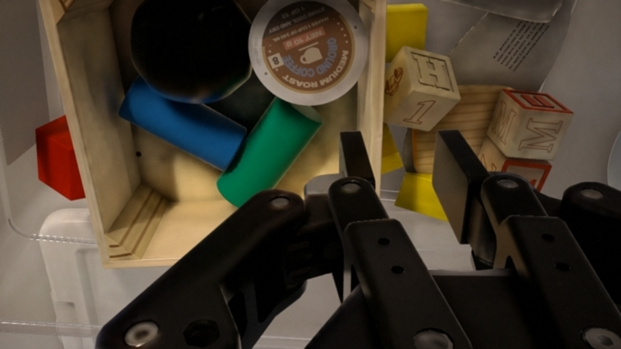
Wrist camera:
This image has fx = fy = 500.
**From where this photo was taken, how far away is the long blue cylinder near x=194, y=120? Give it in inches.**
9.7

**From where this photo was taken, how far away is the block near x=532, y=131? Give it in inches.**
10.9

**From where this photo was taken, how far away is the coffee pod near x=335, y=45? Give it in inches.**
8.4

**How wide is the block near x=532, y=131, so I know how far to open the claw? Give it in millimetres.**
40

